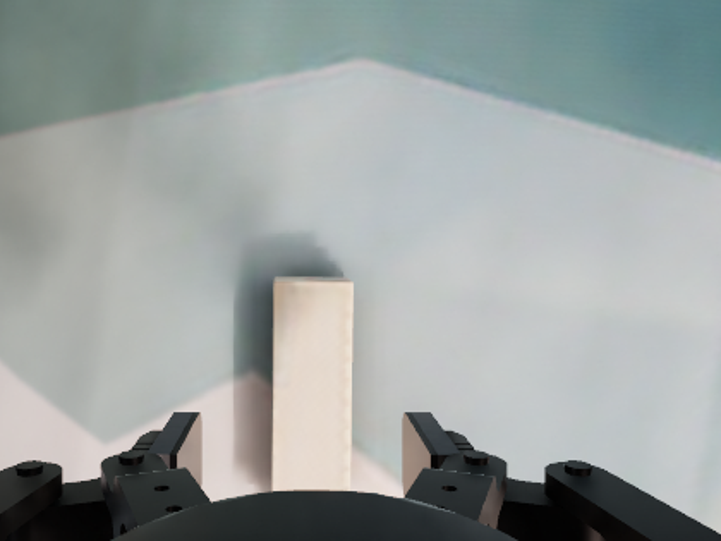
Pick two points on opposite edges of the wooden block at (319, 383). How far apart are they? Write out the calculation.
True size ≈ 2.4 cm
Edges: (273, 383), (351, 384)
Size in pixels = √((351 - 273)² + (384 - 383)²) = 78 px
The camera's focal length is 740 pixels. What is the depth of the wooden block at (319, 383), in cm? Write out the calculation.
Distance = focal length · true size / size in pixels = 740 · 2.4 / 78 = 22.8 cm
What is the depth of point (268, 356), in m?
0.24
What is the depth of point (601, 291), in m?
0.25
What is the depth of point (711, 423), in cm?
24.7
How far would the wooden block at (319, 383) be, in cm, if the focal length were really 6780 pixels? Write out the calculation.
Distance = focal length · true size / size in pixels = 6780 · 2.4 / 78 = 208.6 cm
